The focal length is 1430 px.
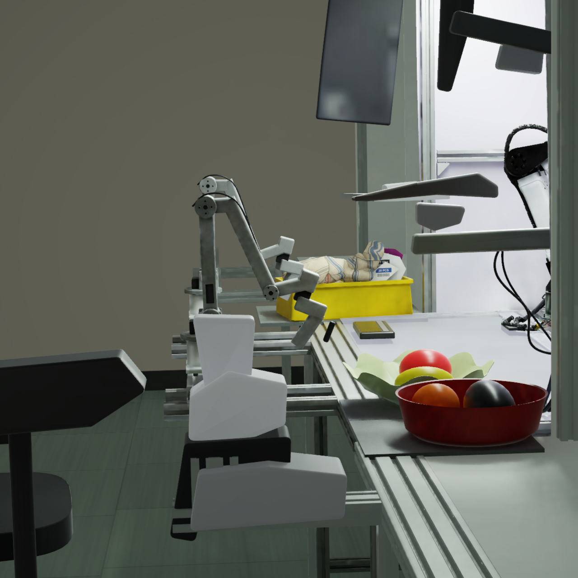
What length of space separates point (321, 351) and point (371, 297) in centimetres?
42.2

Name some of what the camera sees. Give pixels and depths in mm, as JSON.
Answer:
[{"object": "flat rectangular box", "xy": [365, 331], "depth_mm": 3087}]

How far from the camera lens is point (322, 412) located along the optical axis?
8.149ft

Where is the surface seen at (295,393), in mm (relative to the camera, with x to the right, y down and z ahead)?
(11, 189, 2590)

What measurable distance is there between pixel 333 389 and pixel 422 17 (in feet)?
3.790

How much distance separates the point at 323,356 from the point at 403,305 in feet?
1.698

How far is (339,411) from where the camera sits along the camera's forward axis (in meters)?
2.494

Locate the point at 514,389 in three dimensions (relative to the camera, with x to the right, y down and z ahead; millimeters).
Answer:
(351, 156, 2231)

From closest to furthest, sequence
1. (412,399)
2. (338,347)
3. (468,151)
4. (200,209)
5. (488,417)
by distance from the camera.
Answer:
(488,417), (412,399), (200,209), (338,347), (468,151)

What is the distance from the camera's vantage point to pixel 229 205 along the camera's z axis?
2.470 meters

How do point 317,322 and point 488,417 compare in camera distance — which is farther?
point 317,322

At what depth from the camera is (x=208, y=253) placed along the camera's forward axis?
248.0 cm

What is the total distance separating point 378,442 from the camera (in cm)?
212.5

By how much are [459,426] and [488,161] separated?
4.833ft

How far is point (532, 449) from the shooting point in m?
2.063

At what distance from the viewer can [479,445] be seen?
2.076 metres

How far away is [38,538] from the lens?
8.931 ft

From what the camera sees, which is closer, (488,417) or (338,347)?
(488,417)
